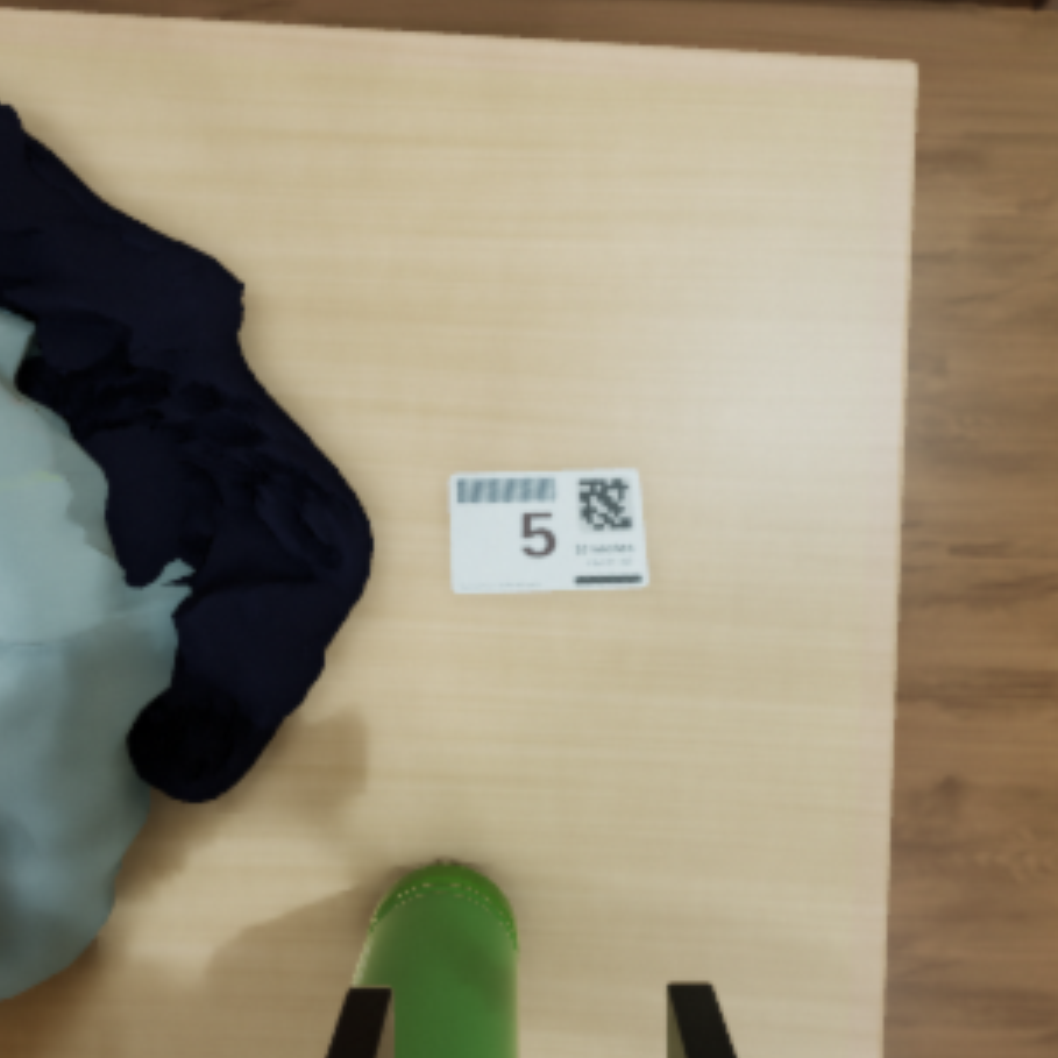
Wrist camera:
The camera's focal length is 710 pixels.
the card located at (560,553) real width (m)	0.053
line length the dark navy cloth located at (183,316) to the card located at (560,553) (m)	0.189
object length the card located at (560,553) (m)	0.086
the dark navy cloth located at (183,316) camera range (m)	0.293
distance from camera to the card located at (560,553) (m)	0.318
